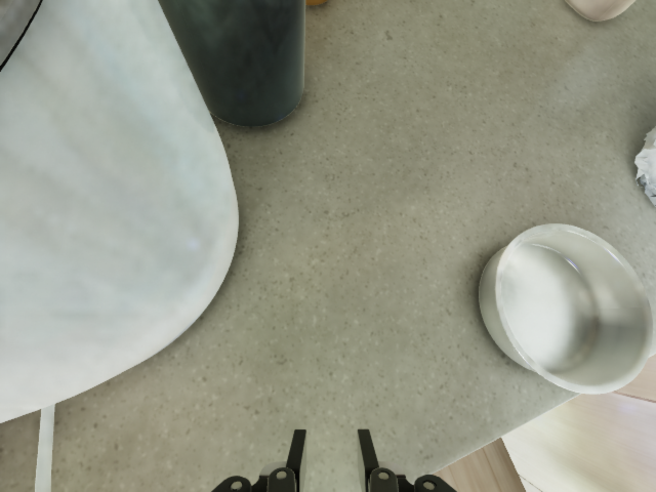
Input: Tell me how far into the scene the spot at (356,78) sits, measured from the camera. In centimeters, please.
Output: The depth is 31.2 centimetres.
Input: From the round dish at (560,294), how far is the spot at (396,248) (centimeters)?
Output: About 16.7 centimetres apart.
Input: How far into the scene is the round dish at (560,294), counting from the camera (centimeters)?
Output: Its depth is about 26.8 centimetres.
